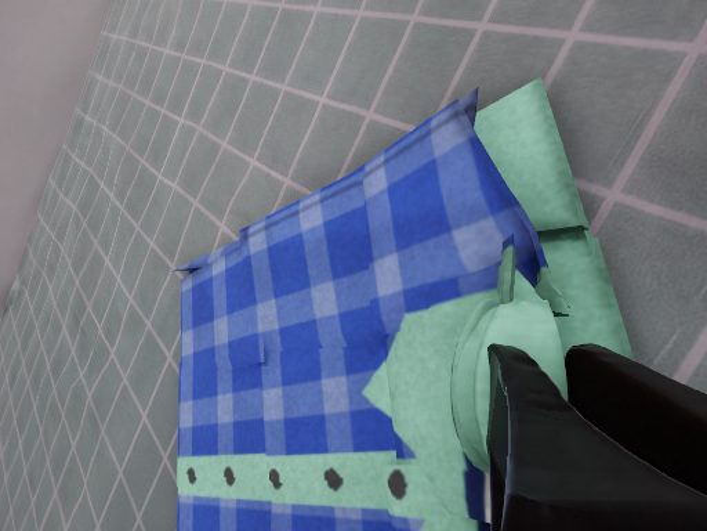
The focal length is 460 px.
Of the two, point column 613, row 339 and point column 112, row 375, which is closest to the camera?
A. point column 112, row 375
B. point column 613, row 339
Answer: B
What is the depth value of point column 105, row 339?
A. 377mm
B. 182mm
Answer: A
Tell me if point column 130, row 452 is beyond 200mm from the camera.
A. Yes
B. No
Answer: A
